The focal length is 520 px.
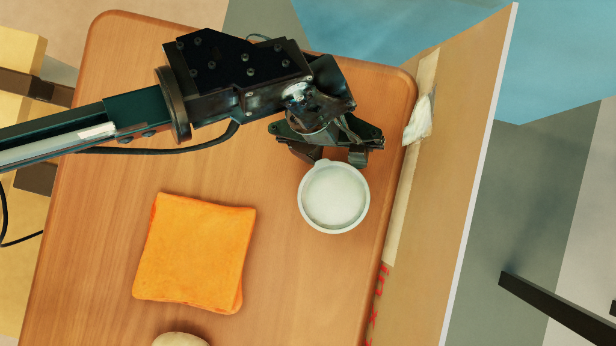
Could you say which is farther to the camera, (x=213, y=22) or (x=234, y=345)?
(x=213, y=22)

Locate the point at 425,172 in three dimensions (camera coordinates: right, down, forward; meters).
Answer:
(0.103, 0.000, 0.459)

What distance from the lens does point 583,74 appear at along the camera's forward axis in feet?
2.41

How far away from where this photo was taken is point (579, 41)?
621 millimetres

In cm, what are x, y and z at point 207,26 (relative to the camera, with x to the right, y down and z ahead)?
(-24.2, -35.3, 124.3)

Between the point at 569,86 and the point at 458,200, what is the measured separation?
549mm

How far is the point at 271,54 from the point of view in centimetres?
32.5

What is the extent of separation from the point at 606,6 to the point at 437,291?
0.35 meters

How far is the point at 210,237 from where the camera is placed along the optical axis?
515 mm

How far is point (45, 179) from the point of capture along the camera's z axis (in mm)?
1073

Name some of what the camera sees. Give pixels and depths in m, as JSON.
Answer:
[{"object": "orange cloth", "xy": [189, 232], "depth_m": 0.516}]

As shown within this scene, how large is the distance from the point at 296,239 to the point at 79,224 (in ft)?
0.74

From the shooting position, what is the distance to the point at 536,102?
3.132 ft

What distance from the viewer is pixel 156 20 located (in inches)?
21.12

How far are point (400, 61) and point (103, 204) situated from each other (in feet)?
1.91

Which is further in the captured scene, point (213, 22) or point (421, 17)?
point (213, 22)

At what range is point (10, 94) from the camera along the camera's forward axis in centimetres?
54.4

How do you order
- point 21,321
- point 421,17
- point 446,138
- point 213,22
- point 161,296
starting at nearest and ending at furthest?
point 446,138
point 161,296
point 421,17
point 21,321
point 213,22
